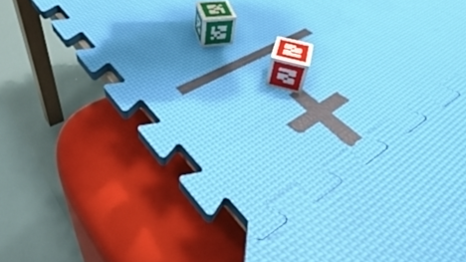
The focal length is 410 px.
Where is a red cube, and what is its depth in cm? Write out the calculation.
Pixel: (296, 67)
Edges: (283, 89), (295, 40)
Size in the image = sqrt((295 - 283)^2 + (89 - 40)^2) = 50 px
Real size ≈ 4.5 cm
Depth = focal length * real size / size in the image = 410 * 4.5 / 50 = 36.9 cm
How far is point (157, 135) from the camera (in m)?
0.32
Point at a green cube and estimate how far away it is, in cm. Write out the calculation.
Pixel: (212, 20)
Edges: (215, 0), (215, 45)
Size in the image = 45 - 0 = 45 px
Real size ≈ 4.5 cm
Depth = focal length * real size / size in the image = 410 * 4.5 / 45 = 41.0 cm
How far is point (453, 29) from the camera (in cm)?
47.2
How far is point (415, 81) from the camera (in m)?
0.40
